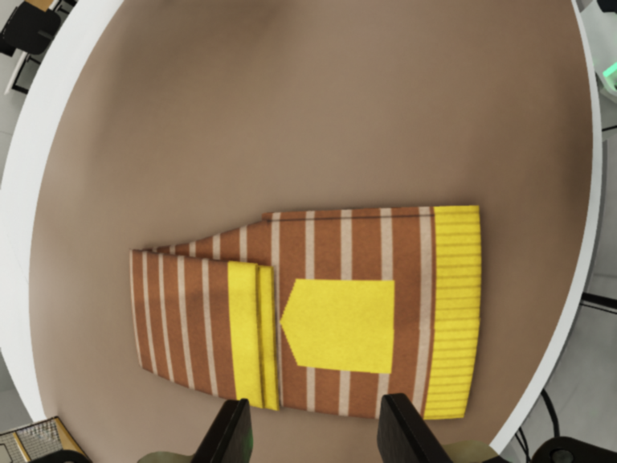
> What's the depth of the brown striped cloth at pixel (353, 302) in this frame? Tell me briefly.
Estimated at 6.9 inches.
> What's the depth of the spot at pixel (301, 295) in this frame? Answer in a sentence.
It's 7.4 inches away.
> Which object has the greater depth, the spot at pixel (19, 237) or the spot at pixel (590, 284)? Tell me briefly.
the spot at pixel (590, 284)
> What's the depth to the spot at pixel (320, 450)? Answer in a sentence.
That's 7.2 inches.
> I'd like to know how much farther the spot at pixel (414, 43) is than the spot at pixel (551, 293) from where the camera is. Answer in a sentence.
I'd say 1.6 inches.
